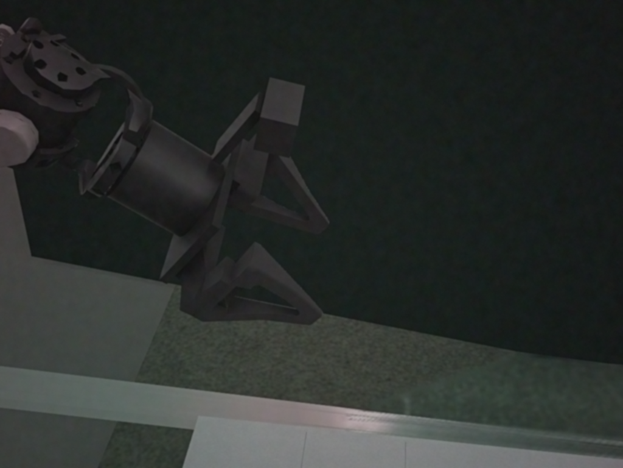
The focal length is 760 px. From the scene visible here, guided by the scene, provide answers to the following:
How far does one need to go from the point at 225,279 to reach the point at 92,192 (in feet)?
0.335

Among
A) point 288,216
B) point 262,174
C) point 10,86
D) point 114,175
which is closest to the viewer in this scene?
point 10,86

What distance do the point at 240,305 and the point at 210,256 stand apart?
0.038 metres

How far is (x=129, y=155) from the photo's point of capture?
456 millimetres

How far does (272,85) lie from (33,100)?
0.137 m

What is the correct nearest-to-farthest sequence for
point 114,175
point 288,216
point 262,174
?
point 114,175
point 262,174
point 288,216

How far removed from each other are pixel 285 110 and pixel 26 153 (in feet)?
0.490

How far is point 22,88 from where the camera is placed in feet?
1.392

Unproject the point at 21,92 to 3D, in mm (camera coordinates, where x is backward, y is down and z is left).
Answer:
(-422, -79, 161)

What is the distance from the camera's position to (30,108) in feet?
1.406

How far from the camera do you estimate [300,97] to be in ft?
1.485

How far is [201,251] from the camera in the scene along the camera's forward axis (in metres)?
0.499

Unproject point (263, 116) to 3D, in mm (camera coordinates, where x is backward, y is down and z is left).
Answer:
(-431, -67, 27)

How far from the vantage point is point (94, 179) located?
1.567ft

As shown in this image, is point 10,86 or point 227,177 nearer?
point 10,86

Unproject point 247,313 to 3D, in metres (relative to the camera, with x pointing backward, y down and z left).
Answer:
(-0.491, 0.051, 0.041)

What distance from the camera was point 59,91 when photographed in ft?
1.429

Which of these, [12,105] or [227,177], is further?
[227,177]

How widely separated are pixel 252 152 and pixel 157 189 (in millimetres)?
81

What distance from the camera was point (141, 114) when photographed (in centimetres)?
45.7

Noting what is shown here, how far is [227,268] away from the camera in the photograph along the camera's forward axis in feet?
1.524

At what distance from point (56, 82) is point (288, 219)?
0.668 ft

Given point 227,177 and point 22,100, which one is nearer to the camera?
point 22,100
